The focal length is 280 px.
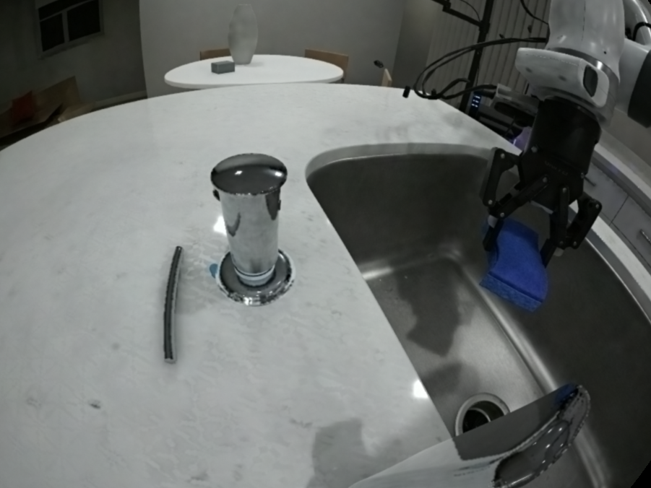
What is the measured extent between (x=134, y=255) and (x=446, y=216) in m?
0.530

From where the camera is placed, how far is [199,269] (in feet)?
0.588

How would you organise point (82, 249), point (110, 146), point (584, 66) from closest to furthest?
point (584, 66) → point (82, 249) → point (110, 146)

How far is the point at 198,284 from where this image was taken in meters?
0.170

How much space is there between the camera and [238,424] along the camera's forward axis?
11.5 cm

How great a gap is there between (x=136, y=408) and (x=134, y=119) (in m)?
0.461

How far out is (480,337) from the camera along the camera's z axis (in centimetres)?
43.5

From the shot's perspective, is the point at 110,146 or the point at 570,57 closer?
the point at 570,57

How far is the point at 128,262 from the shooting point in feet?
0.566

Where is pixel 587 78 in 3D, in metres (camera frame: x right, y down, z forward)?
(0.203, -0.122, 0.118)

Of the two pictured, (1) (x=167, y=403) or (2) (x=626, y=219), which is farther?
(2) (x=626, y=219)

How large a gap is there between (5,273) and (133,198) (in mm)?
158

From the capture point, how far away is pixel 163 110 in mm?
400

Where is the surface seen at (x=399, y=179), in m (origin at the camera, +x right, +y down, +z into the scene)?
(0.115, -0.100, 0.418)

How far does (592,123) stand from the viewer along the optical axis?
5.95 inches

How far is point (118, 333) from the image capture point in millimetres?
134

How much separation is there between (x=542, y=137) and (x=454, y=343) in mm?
356
